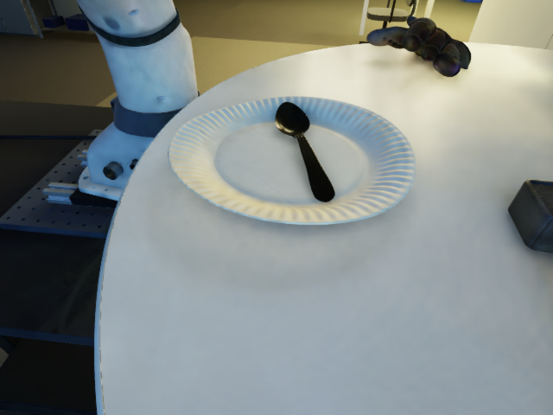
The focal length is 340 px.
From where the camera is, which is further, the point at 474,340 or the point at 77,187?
the point at 77,187

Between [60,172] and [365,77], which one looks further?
[60,172]

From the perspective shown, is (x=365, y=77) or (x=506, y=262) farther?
(x=365, y=77)

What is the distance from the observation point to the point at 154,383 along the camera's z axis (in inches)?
6.57

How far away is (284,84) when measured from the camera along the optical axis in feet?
1.555

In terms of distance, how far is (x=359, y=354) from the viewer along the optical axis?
7.09 inches

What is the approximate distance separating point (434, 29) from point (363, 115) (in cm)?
30.9

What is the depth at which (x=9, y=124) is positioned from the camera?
78.8cm

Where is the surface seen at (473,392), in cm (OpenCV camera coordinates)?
(9.8, 9.2, 16.7)

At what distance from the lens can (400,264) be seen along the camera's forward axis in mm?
229

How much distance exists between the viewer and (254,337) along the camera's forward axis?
0.611 feet

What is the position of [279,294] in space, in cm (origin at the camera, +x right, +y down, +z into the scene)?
(0.2, 5.4, 20.8)

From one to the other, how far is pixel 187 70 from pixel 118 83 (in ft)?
0.293

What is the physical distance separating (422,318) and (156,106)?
398 millimetres

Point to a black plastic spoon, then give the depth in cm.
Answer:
[291, 124], 36.6 cm

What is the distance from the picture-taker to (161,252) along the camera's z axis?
0.232 metres

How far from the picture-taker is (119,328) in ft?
0.620

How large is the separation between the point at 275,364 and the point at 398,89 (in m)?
0.419
